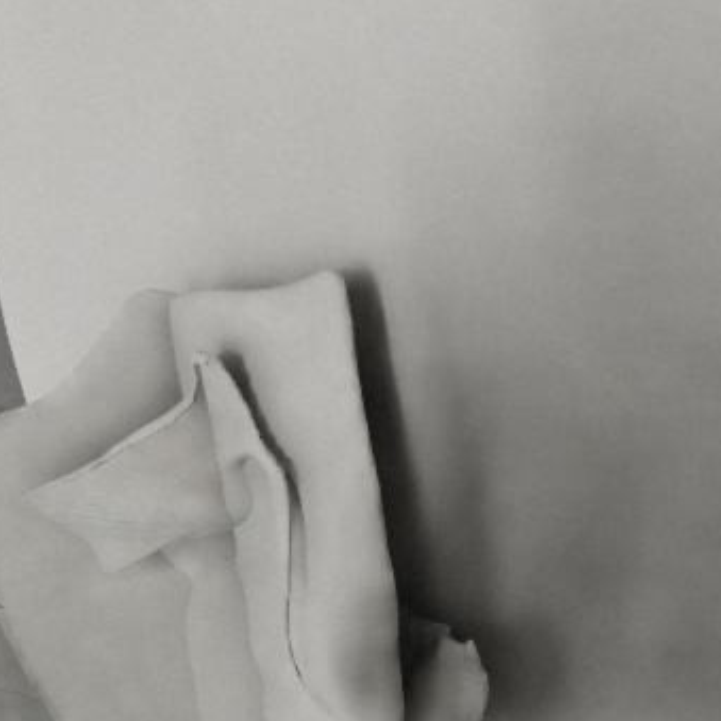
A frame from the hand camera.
(1) So how far away from us is the surface at column 94, row 156 in this picture in meters? Return JSON.
Solution: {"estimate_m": 0.199}
(2) How far away does the white cloth at column 245, row 496 sit from the point where this was shot in meters? Return JSON.
Solution: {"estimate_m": 0.136}
(3) What's the depth to the surface at column 549, row 568 in meters? Return JSON.
Solution: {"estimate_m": 0.105}
(4) distance from camera to the surface at column 454, row 247 in meters? Return JSON.
Solution: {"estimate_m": 0.107}
(5) Compare the depth of the surface at column 630, row 426 and the surface at column 422, row 254. Which is farther? Return JSON.
Solution: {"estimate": "surface at column 422, row 254"}
(6) For this image, determine the depth of the surface at column 594, row 696. Report lengths in meters. Return JSON.
Solution: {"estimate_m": 0.102}
